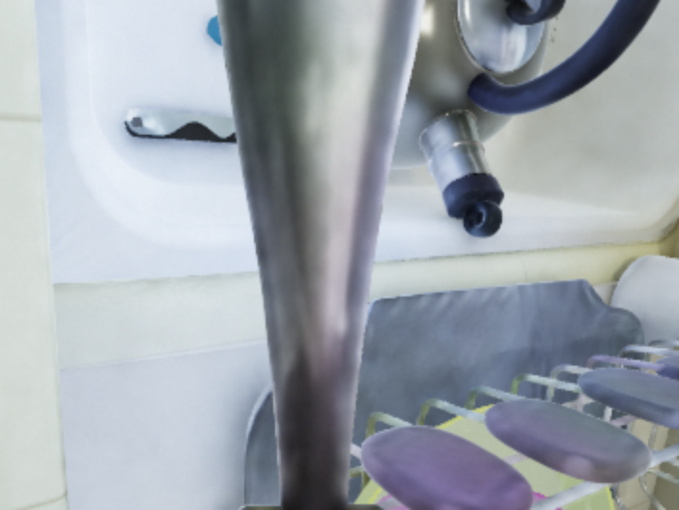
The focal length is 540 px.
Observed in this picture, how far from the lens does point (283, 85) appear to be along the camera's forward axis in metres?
0.068

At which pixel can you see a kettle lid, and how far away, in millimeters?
(504, 6), 352 millimeters

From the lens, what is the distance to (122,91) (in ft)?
1.212

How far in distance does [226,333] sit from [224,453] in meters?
0.065

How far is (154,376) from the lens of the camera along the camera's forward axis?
241 millimetres

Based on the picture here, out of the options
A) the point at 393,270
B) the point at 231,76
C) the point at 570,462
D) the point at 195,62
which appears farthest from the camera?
the point at 195,62

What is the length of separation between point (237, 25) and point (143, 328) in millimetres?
194

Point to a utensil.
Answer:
(181, 131)

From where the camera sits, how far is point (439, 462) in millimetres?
180

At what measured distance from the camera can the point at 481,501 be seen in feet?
0.524

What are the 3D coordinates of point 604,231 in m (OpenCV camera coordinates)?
(0.195, -0.015, 0.434)

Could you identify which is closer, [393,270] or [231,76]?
[231,76]

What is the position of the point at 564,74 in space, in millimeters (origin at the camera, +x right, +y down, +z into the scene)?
(116, -94, 309)

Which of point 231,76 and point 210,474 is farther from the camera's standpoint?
point 210,474

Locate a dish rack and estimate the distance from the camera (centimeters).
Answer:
[445, 355], 31.2 centimeters

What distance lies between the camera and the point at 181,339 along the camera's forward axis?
0.244 metres

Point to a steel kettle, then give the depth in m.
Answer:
(452,110), 0.370 m

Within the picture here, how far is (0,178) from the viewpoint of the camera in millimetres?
187

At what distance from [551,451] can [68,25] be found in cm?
24.4

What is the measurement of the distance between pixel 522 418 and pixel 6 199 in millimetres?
213

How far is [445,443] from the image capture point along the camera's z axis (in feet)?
0.635
